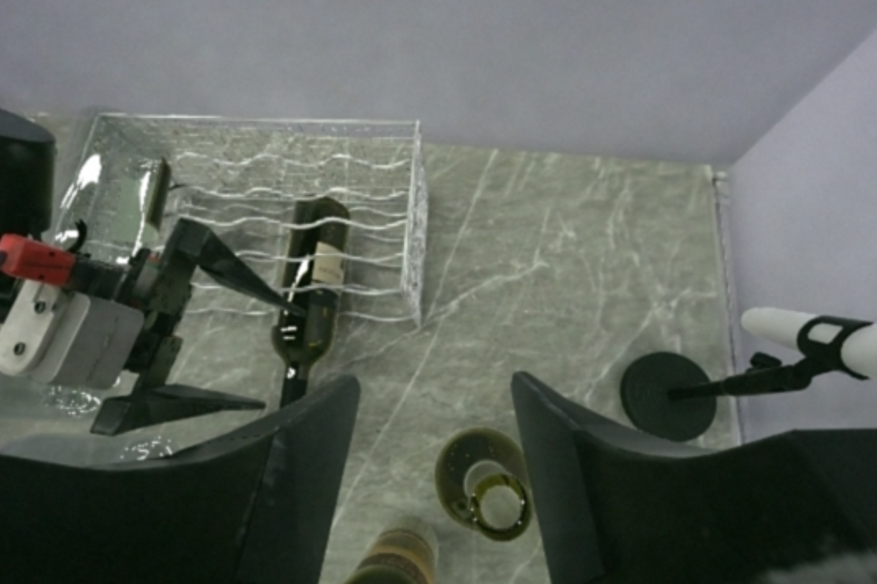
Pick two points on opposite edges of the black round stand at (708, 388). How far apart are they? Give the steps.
Actual span ≈ 21.8 cm
Opposite edges: (623, 407), (842, 359)
Apparent span = √((842 - 623)² + (407 - 359)²) = 224 px
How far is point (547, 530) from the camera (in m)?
0.11
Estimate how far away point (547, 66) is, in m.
0.45
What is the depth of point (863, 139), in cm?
37.3
